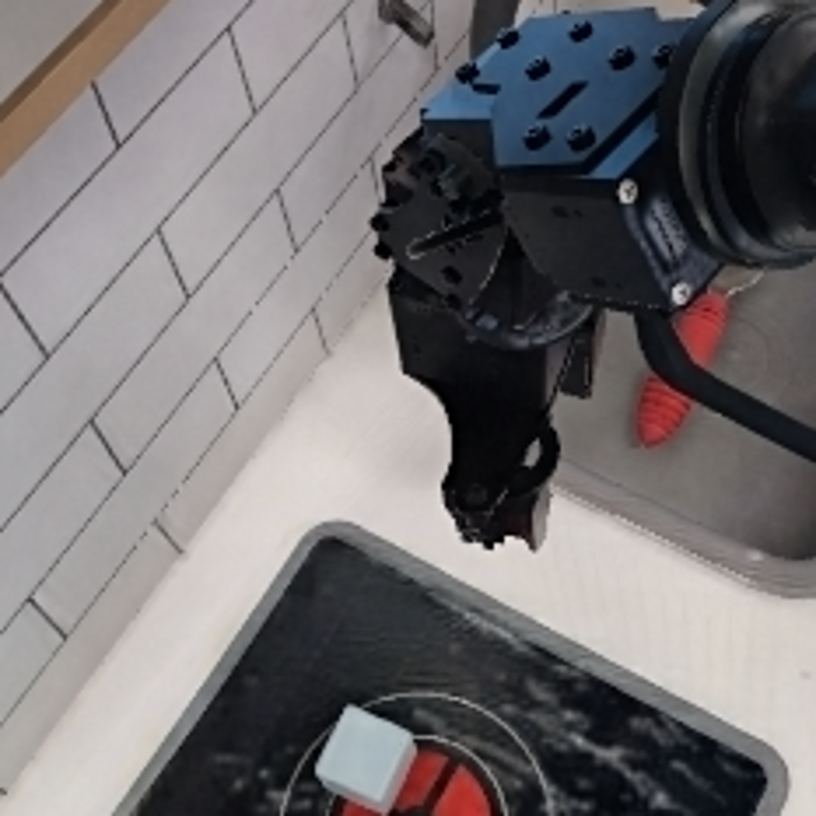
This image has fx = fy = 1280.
- What depth would a depth sensor at the camera report for the cube in cm? Answer in JSON.
- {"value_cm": 41.4}
- I'm wondering whether the cube is less wide than 1.4 centimetres. Answer in JSON.
- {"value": false}
